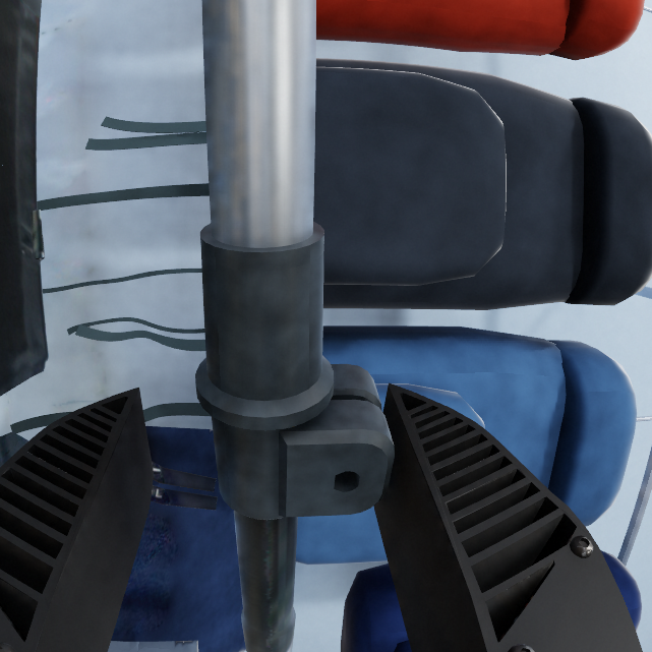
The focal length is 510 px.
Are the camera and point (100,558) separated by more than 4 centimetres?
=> yes
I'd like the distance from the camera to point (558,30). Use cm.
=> 53.4
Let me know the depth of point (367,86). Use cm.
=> 44.5
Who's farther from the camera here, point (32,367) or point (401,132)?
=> point (401,132)
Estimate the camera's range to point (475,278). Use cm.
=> 54.7
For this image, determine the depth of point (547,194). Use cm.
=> 53.3
